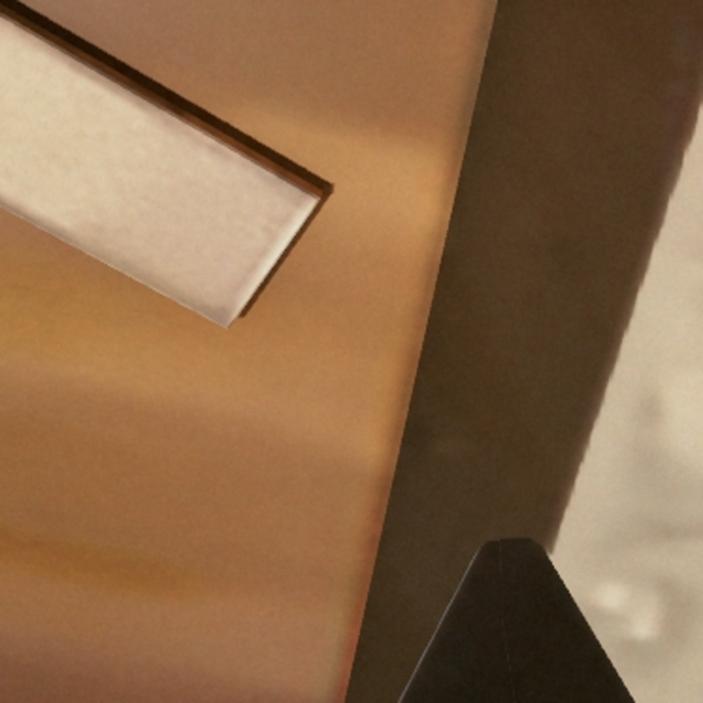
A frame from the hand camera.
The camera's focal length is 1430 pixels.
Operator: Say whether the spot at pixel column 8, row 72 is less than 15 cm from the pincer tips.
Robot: Yep
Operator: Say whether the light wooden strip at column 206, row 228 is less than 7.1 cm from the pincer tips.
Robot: Yep
